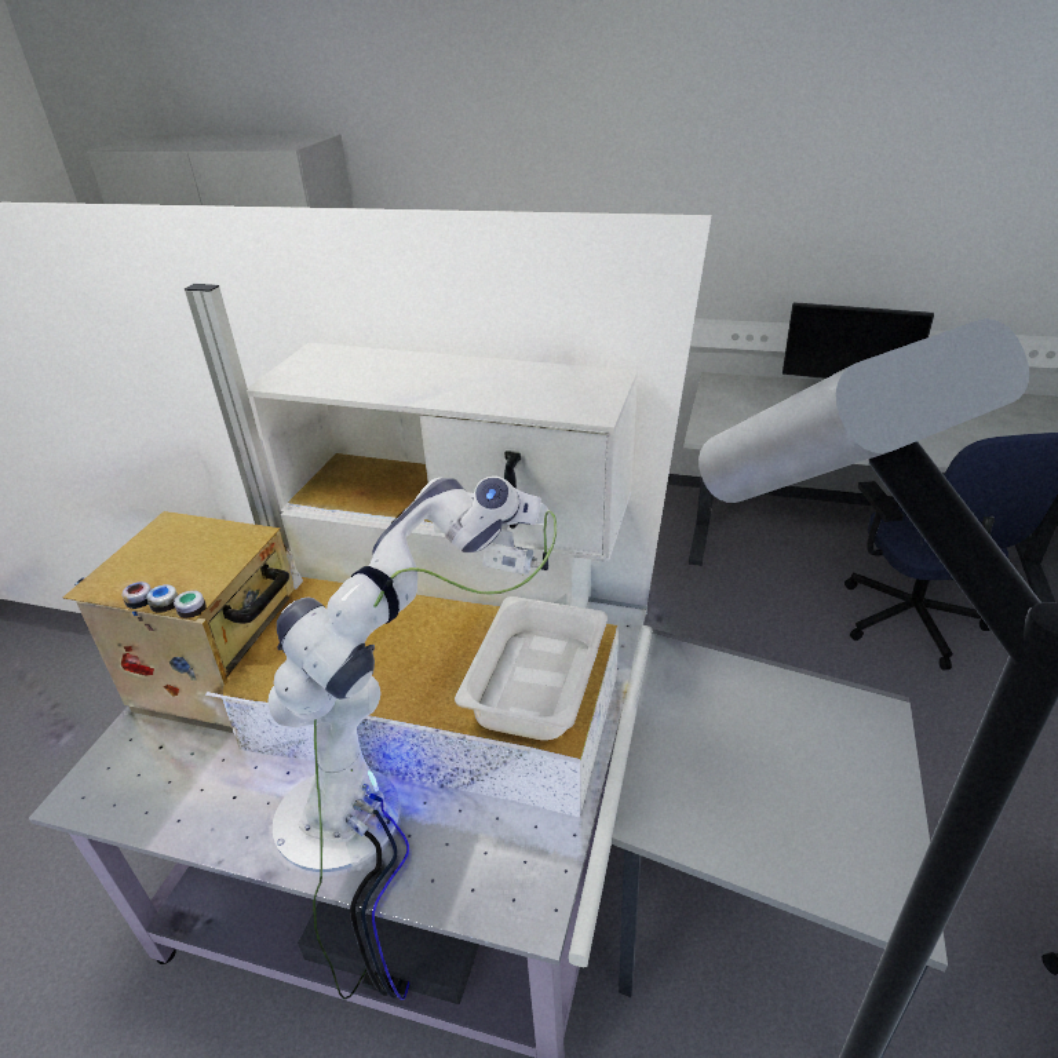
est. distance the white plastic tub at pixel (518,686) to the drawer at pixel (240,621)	75 cm
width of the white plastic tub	29 cm
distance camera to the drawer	205 cm
